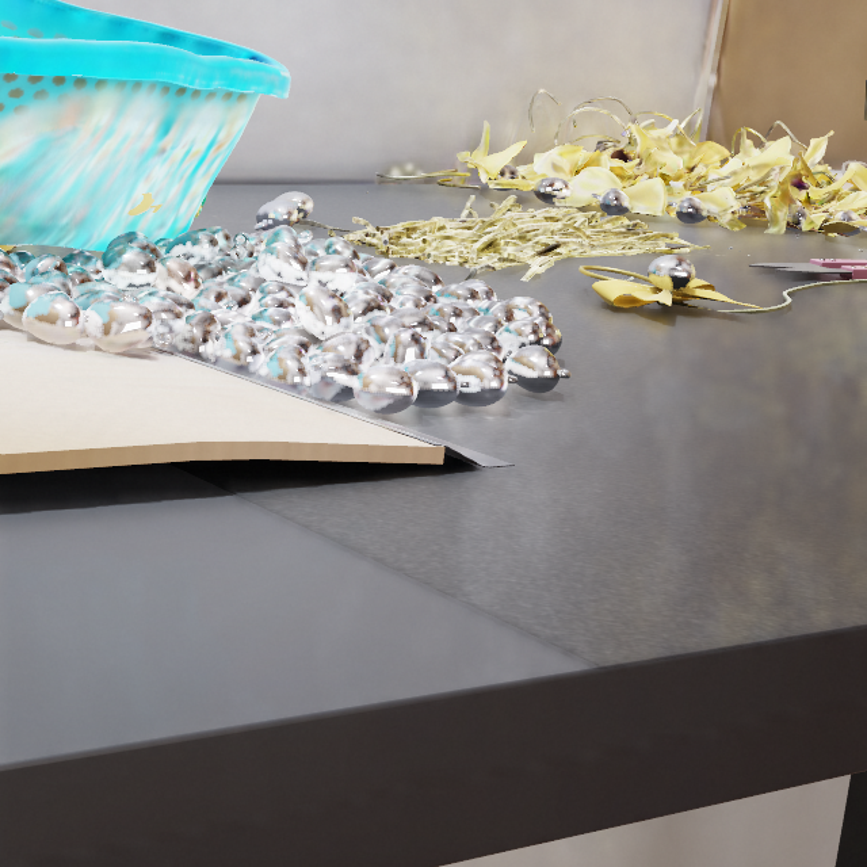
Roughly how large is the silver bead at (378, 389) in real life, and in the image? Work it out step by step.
Physical size ≈ 1.6 cm
Edge pixels: (353, 389), (416, 389)
Size in the image = 416 - 353 = 63 px
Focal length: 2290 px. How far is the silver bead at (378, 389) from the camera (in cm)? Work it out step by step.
Distance = focal length · physical size / size in the image = 2290 · 1.6 / 63 = 58.2 cm
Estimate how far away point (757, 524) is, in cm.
50.7
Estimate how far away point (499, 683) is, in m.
0.382
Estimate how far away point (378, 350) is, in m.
0.600
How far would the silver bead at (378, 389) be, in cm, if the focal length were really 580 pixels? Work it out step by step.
Distance = focal length · physical size / size in the image = 580 · 1.6 / 63 = 14.7 cm
